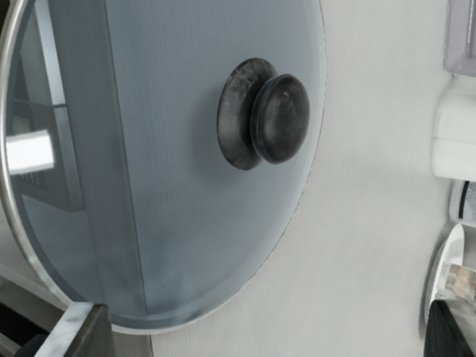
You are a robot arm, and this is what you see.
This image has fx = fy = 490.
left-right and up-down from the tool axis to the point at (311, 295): 3.5 centimetres right / 18.3 centimetres down
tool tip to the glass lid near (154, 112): 12.0 centimetres
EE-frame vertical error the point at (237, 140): 0.4 centimetres up
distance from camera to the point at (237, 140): 24.4 centimetres
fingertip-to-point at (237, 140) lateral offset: 1.7 centimetres left
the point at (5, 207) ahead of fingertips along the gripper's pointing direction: 6.8 centimetres
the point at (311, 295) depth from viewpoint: 44.4 centimetres
